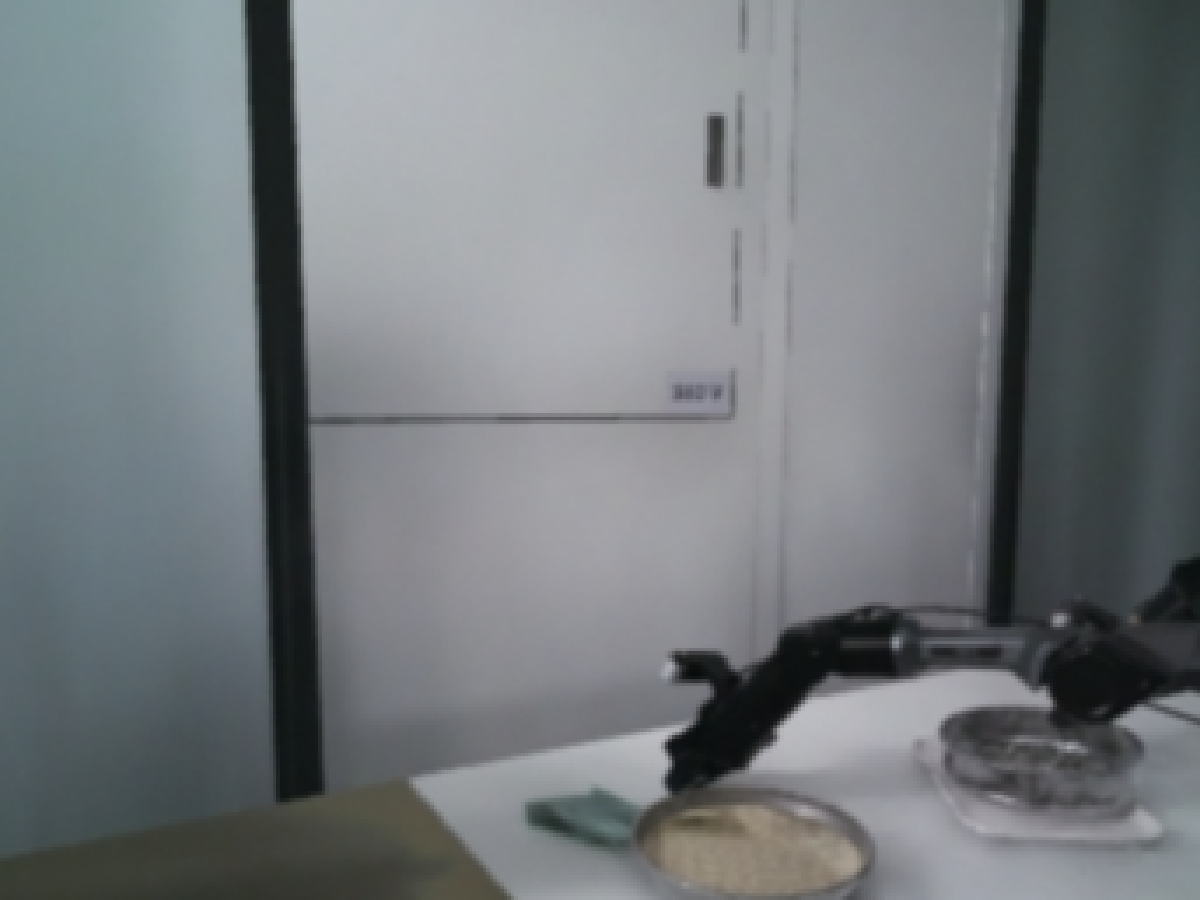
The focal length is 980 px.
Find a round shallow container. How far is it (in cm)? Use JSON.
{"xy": [764, 877], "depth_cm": 82.5}
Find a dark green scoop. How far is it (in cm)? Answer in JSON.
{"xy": [617, 817], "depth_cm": 98.1}
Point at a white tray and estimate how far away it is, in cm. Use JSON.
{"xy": [1086, 828], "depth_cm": 97.7}
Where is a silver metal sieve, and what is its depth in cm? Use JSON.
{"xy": [1044, 786], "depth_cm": 98.8}
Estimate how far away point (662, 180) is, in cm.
165.3
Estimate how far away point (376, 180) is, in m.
1.40
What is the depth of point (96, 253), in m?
1.23
